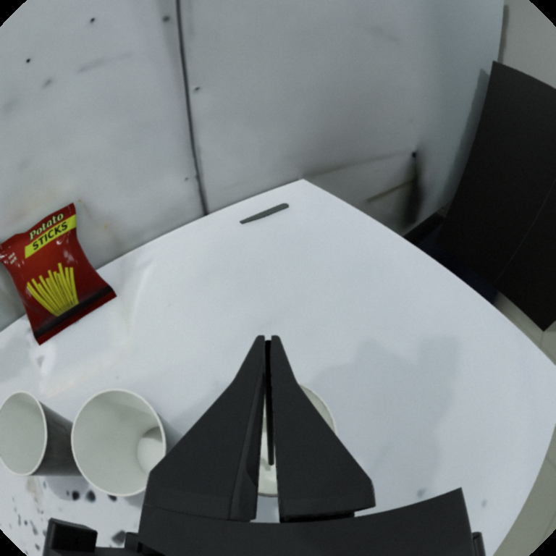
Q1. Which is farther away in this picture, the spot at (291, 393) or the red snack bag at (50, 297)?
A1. The red snack bag at (50, 297) is more distant.

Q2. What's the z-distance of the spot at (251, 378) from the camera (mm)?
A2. Looks like 78 millimetres.

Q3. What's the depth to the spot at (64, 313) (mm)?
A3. The spot at (64, 313) sits about 252 millimetres away.

